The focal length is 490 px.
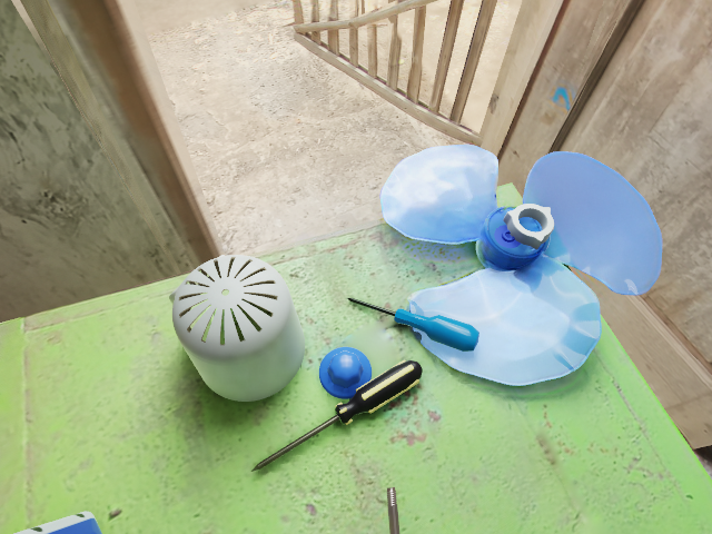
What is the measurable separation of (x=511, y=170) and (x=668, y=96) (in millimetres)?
480

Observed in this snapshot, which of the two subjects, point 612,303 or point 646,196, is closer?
point 646,196

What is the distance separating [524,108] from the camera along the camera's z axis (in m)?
1.11

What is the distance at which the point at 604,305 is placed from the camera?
113.5 cm

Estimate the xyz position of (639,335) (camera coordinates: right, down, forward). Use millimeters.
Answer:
(614, 148, 1072)

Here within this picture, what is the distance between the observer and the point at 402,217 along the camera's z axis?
0.59 meters

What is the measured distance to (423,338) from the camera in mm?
545

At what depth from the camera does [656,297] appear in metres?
0.99

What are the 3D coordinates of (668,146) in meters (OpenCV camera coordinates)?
(0.524, -0.203, 0.829)

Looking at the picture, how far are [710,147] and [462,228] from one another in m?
0.48

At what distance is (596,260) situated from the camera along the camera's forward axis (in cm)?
57.9

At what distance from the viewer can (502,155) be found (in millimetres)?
1270

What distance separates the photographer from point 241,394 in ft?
1.60

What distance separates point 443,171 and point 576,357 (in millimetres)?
283

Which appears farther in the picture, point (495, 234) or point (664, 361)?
point (664, 361)

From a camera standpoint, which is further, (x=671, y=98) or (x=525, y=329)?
(x=671, y=98)

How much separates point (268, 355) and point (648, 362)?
0.96 m
